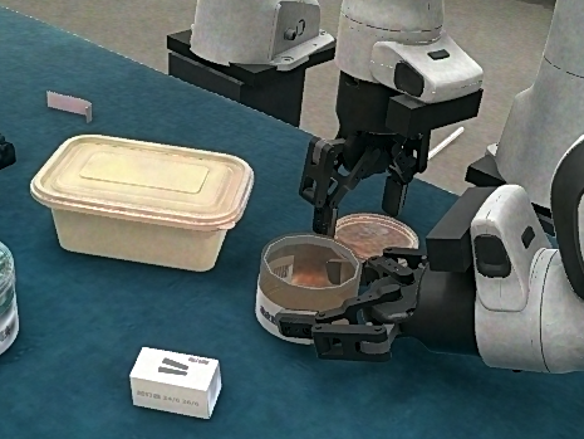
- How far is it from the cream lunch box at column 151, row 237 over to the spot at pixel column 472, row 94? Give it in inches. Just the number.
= 11.9
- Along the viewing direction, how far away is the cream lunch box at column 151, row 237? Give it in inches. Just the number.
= 28.8
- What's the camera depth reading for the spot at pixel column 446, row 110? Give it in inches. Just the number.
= 27.8
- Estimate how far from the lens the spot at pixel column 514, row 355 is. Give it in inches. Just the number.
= 22.6
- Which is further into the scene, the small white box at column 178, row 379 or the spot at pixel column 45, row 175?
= spot at pixel column 45, row 175
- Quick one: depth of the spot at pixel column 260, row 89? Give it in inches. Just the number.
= 46.2
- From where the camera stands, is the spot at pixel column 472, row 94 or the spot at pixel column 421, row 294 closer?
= spot at pixel column 421, row 294
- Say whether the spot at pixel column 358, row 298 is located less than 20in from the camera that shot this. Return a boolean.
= False
